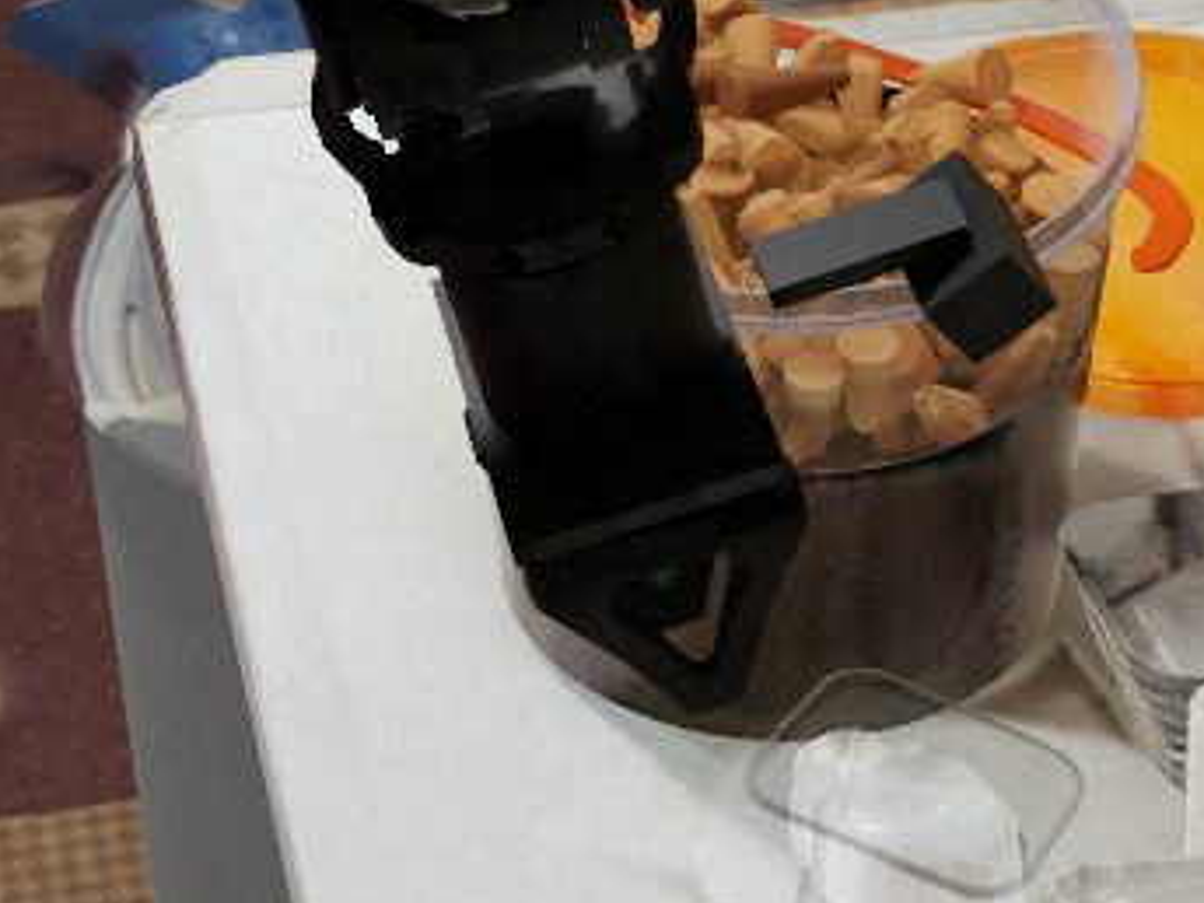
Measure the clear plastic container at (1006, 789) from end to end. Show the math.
Real size ~ 8.5 cm
Edge pixels: (784, 722), (1053, 844)
Size in the image = sqrt((1053 - 784)**2 + (844 - 722)**2) = 295 px
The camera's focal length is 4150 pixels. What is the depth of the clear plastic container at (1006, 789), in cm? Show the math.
Distance = focal length * real size / size in the image = 4150 * 8.5 / 295 = 119.6 cm
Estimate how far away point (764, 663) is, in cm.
118.5
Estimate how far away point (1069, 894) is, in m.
1.07
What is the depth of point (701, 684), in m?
1.01
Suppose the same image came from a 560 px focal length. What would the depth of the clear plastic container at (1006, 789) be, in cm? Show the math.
Distance = focal length * real size / size in the image = 560 * 8.5 / 295 = 16.1 cm
